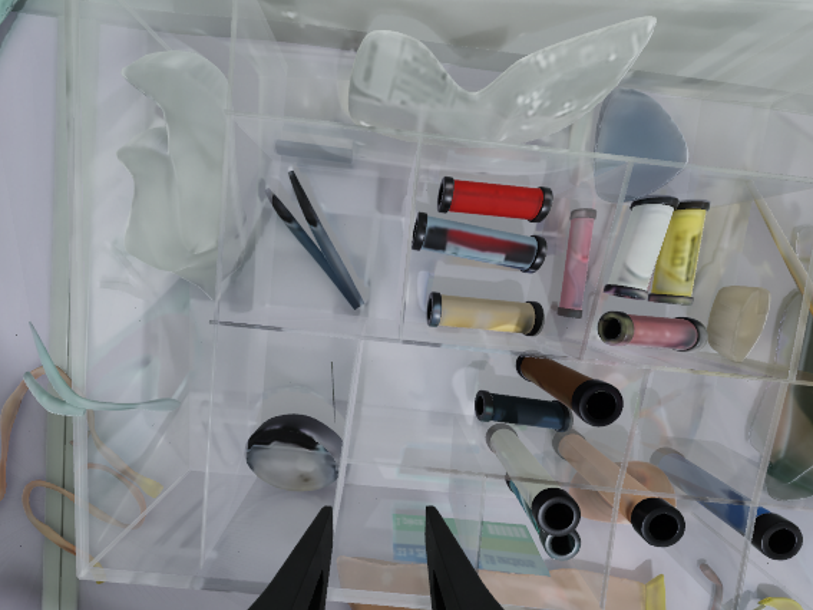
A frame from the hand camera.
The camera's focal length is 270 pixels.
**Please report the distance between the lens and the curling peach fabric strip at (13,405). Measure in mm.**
About 163 mm.

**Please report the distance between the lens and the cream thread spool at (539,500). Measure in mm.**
About 113 mm.

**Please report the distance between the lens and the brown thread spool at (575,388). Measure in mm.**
About 113 mm.

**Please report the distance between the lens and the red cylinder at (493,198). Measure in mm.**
About 138 mm.

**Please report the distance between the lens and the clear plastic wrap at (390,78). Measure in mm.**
About 109 mm.

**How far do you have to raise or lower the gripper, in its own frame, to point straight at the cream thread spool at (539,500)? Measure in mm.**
Down by 13 mm.

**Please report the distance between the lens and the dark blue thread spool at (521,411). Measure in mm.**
About 148 mm.

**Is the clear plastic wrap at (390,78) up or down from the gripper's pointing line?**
Up.

